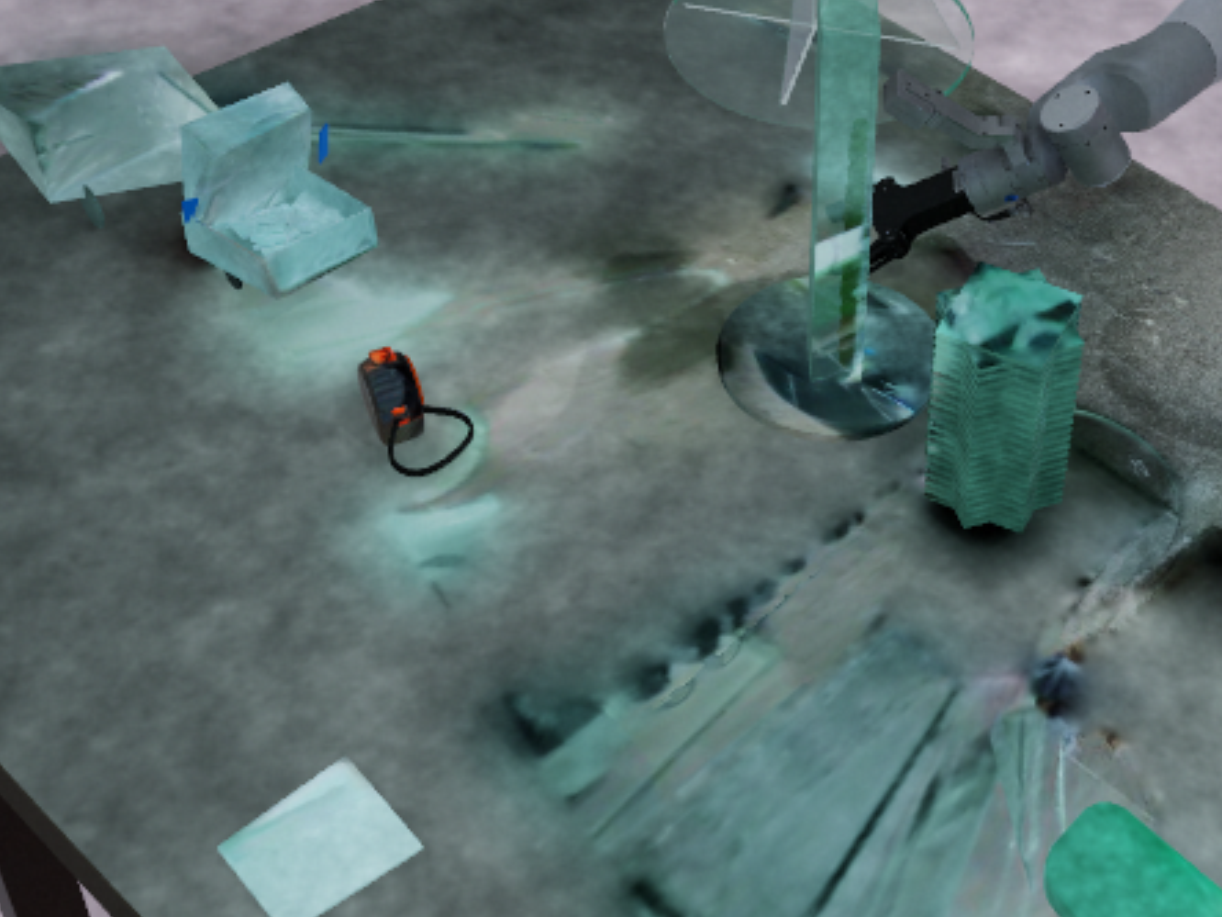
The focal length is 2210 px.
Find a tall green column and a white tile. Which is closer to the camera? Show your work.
Tall green column: at (821, 323), depth ≈ 193.1 cm
White tile: at (326, 866), depth ≈ 159.4 cm
Comparison: 159.4 < 193.1
Answer: white tile
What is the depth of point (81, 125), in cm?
204.3
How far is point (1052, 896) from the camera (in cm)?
147.3
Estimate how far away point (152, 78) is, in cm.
209.6
